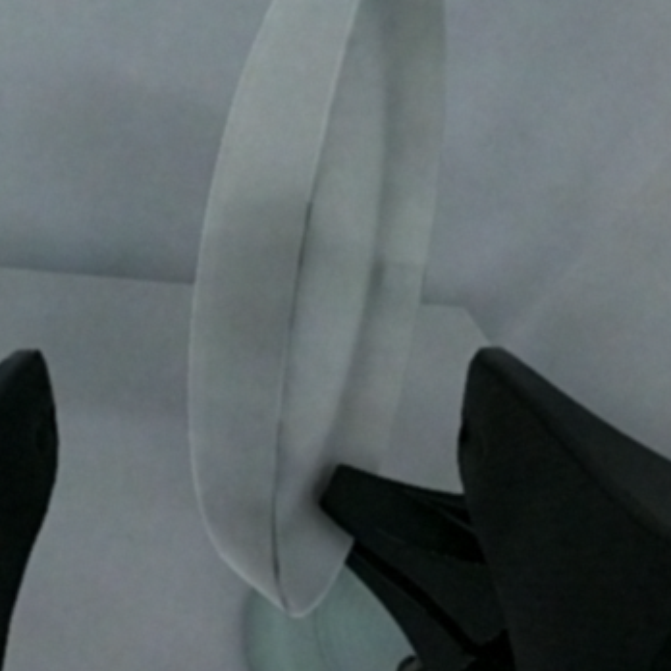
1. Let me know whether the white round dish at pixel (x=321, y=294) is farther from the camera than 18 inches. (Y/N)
N
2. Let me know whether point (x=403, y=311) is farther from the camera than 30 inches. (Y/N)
N
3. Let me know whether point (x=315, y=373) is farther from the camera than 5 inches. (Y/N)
Y
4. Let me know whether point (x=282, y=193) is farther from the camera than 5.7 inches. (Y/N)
N
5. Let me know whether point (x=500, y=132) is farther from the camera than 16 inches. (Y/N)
Y
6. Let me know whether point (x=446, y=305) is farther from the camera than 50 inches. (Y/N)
N
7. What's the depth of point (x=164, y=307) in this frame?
Somewhere near 21.1 inches.
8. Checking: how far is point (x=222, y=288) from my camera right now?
That's 4.5 inches.
